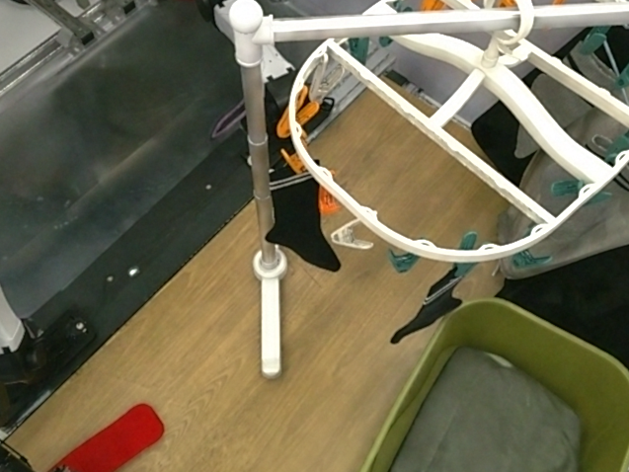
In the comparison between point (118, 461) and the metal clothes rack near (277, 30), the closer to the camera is the metal clothes rack near (277, 30).
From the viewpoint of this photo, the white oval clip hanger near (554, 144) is 62.1 cm away.
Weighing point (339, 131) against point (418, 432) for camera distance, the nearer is point (418, 432).
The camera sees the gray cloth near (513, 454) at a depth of 84.7 cm.
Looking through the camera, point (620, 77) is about 73.7 cm away.
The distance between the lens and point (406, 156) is 116.4 cm.
